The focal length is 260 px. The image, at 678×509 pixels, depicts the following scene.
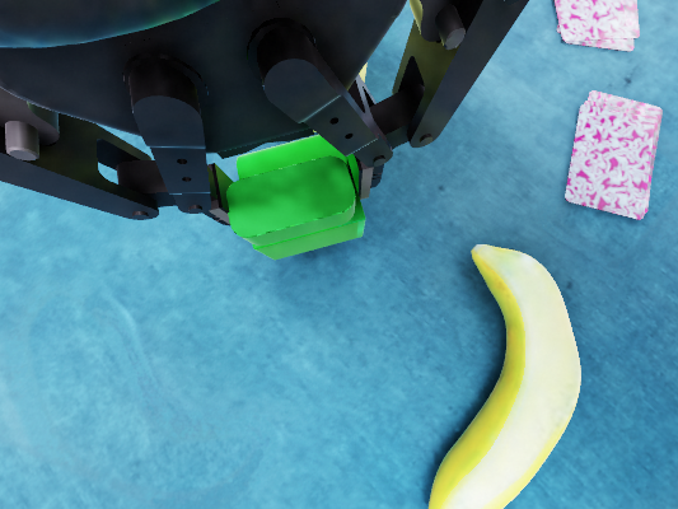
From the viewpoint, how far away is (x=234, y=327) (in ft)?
0.627

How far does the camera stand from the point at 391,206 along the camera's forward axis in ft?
0.663

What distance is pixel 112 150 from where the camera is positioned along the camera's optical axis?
0.091m

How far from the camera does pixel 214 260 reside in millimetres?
201

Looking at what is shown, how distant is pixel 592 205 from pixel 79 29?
0.274 m

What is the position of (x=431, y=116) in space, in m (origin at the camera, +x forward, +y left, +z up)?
(0.086, -0.031, 0.047)

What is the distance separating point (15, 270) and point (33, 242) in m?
0.025

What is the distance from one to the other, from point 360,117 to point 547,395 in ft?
0.576

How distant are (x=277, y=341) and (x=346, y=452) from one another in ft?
0.286

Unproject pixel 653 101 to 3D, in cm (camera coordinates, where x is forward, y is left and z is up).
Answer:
(20.8, -25.8, 12.6)

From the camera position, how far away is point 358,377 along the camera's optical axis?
181 millimetres

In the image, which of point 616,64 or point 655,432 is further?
point 616,64

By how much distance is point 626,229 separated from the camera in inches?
7.49

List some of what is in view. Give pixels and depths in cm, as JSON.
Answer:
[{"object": "yellow banana", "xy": [510, 442], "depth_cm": 13.8}, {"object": "green toy block", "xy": [290, 183], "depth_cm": 12.0}]

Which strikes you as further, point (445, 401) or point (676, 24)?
point (676, 24)

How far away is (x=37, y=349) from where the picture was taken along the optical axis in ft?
0.640

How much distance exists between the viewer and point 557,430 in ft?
0.449

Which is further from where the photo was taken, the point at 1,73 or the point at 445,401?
the point at 445,401
